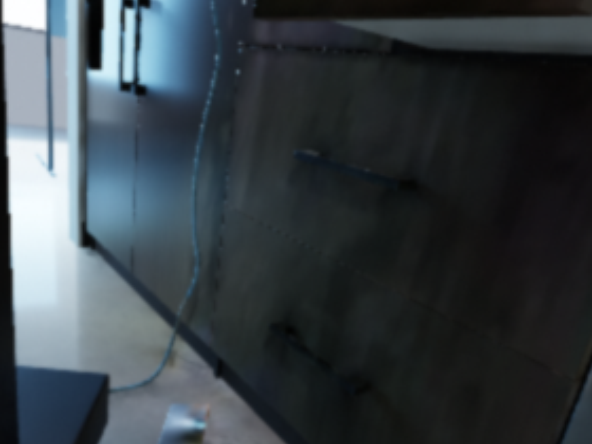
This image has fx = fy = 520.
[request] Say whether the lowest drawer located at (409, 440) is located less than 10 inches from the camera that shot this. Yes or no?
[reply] no
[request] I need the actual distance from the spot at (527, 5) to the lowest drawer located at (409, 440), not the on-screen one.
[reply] 21.4 inches
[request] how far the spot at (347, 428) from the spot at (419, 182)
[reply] 15.4 inches
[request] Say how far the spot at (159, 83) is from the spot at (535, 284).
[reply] 40.1 inches
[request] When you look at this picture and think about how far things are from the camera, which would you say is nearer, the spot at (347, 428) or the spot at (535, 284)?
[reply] the spot at (535, 284)
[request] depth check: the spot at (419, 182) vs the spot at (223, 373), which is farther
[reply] the spot at (223, 373)
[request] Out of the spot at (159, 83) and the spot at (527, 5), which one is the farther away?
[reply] the spot at (159, 83)
